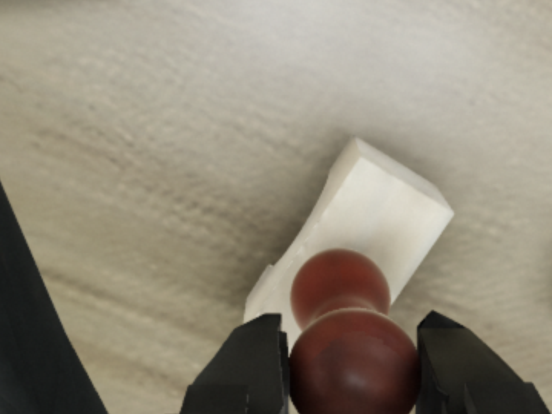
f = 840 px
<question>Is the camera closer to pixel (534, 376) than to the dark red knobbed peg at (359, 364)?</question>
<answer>no</answer>
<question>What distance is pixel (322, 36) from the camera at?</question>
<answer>I'd estimate 23.5 cm.</answer>
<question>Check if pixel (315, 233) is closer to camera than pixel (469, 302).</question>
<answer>yes</answer>
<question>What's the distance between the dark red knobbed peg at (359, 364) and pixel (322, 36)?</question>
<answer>10.7 cm</answer>
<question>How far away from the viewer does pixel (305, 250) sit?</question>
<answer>About 22.1 cm from the camera.</answer>
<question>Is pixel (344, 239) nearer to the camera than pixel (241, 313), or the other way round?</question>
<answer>Pixel (344, 239) is closer to the camera.</answer>
